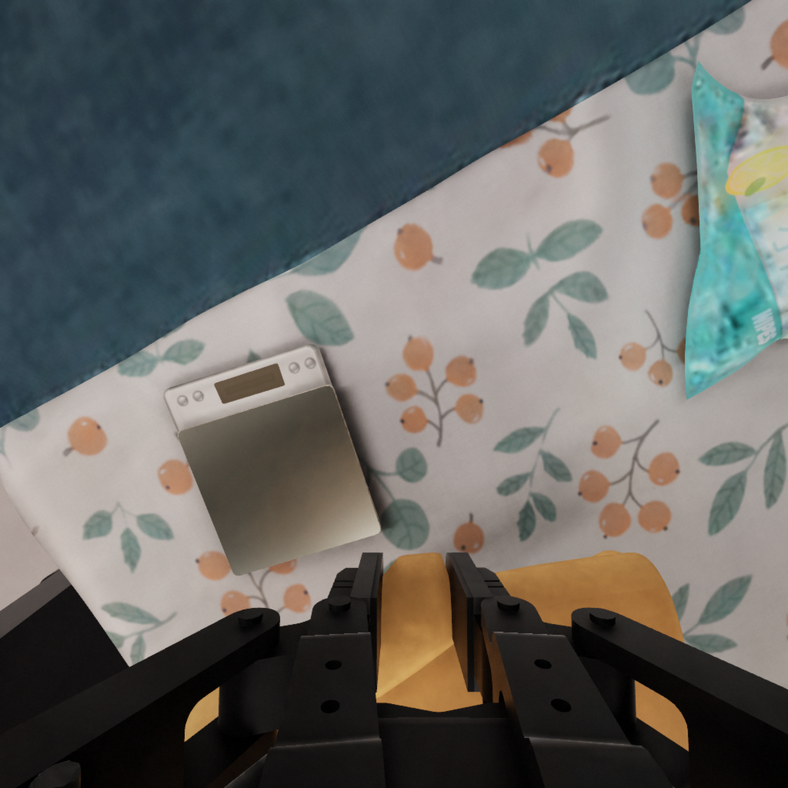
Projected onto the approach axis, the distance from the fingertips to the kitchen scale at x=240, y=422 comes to 0.11 metres.
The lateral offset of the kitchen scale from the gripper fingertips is 0.10 metres left.
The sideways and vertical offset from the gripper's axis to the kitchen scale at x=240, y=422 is 0.10 metres left and 0.05 metres up.
